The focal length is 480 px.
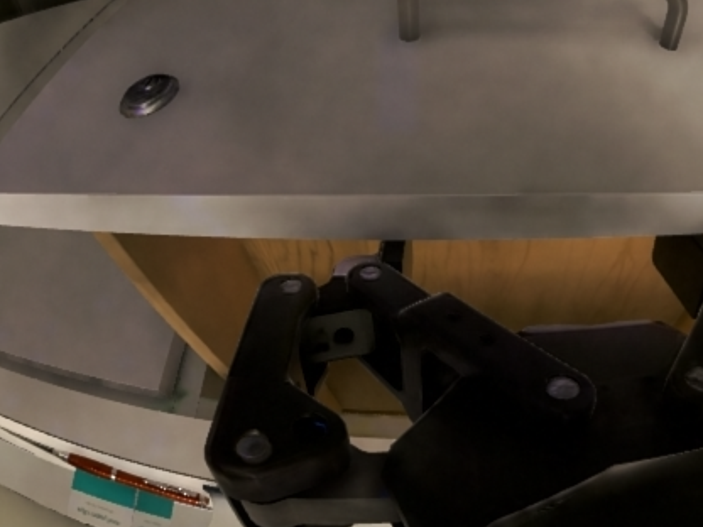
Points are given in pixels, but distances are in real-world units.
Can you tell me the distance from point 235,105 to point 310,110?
27 mm

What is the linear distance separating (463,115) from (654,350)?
0.083 metres

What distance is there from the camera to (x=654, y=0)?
16.2cm

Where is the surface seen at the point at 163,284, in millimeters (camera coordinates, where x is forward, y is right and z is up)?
(234, -96, -13)

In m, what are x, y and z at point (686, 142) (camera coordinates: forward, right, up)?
(0.112, 0.096, 0.032)

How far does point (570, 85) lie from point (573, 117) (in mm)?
17

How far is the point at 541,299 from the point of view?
351mm

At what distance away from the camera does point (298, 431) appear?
0.257 feet

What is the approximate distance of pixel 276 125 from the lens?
140 millimetres

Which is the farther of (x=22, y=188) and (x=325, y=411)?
(x=22, y=188)

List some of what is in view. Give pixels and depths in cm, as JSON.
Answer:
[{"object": "red pen", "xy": [81, 461], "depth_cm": 34.0}]

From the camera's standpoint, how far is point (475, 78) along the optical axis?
0.461 ft

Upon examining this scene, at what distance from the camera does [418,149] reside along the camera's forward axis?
125mm

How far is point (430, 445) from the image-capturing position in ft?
0.242

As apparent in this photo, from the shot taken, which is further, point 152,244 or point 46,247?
point 46,247

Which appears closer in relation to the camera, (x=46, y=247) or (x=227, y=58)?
(x=227, y=58)

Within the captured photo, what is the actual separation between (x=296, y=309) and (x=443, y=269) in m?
0.235

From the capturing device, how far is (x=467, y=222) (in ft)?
0.399
